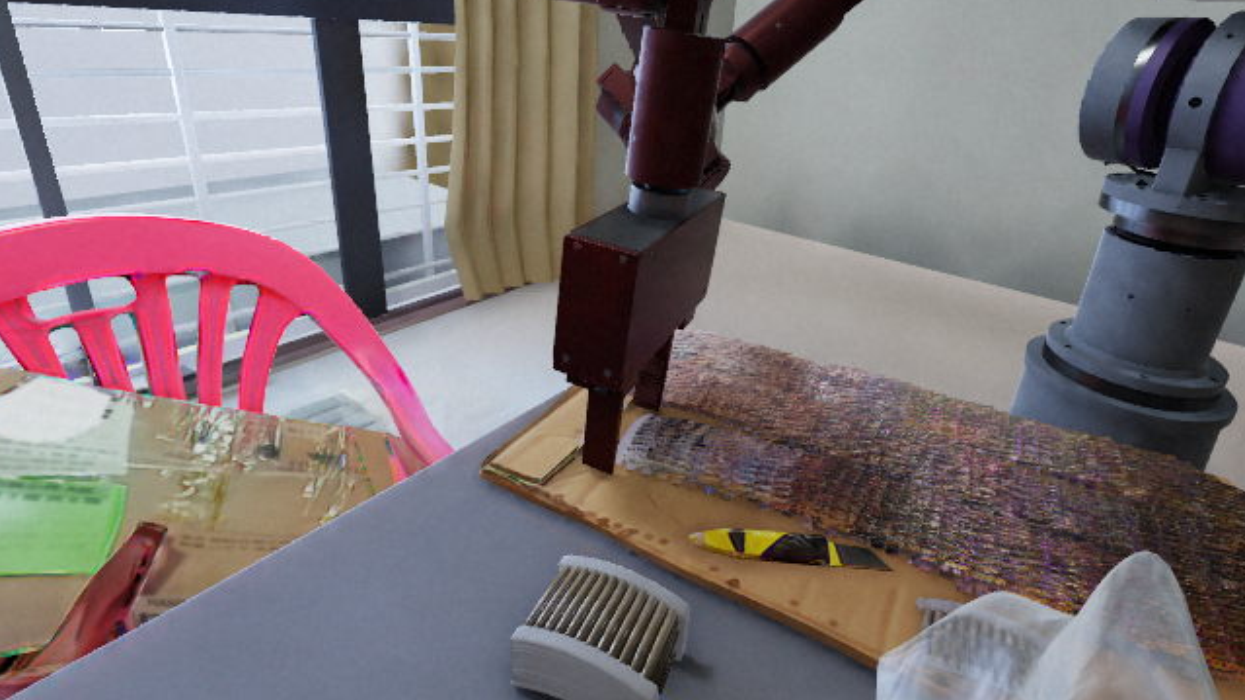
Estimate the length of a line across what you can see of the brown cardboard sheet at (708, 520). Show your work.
Real span ≈ 27.1 cm
Endpoints: (524, 428), (921, 627)
Apparent span = √((921 − 524)² + (627 − 428)²) = 444 px
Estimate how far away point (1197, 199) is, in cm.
48.7
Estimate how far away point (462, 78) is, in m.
2.047
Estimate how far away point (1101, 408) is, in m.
0.543
